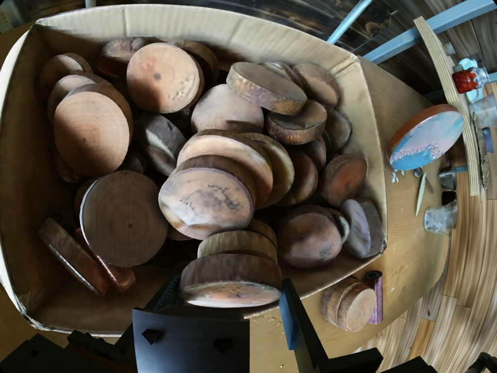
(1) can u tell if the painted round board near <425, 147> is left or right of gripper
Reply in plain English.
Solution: With the gripper as reference, the painted round board near <425, 147> sits to the right.
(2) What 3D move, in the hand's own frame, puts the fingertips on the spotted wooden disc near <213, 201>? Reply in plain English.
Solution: To land the fingertips on the spotted wooden disc near <213, 201>, translate the gripper 1.1 cm left, 6.3 cm up and 1.8 cm forward.
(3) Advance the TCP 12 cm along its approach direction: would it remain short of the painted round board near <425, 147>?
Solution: yes
